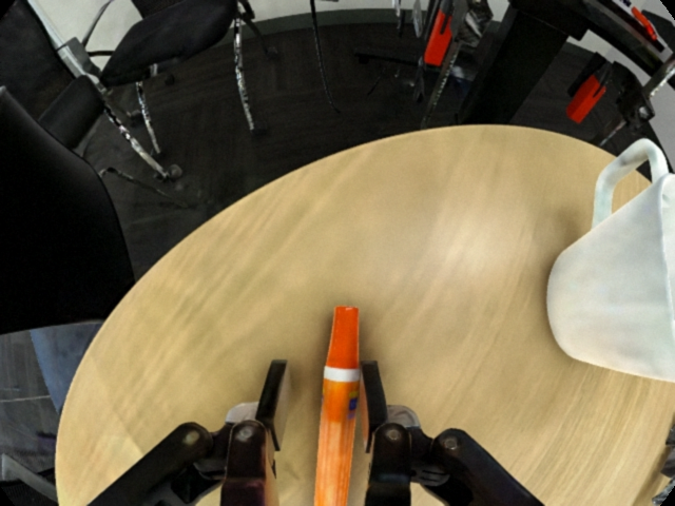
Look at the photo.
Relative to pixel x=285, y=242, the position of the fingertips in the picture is lower.
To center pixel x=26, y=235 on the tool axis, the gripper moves 0.330 m left and 0.057 m up.
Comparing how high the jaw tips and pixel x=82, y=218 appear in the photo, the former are lower.
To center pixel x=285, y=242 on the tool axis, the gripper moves 0.021 m left and 0.052 m up.
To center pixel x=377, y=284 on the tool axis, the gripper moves 0.025 m right and 0.035 m up.
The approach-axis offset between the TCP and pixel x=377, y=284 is 0.027 m.
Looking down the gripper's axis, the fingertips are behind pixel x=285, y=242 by 0.039 m.
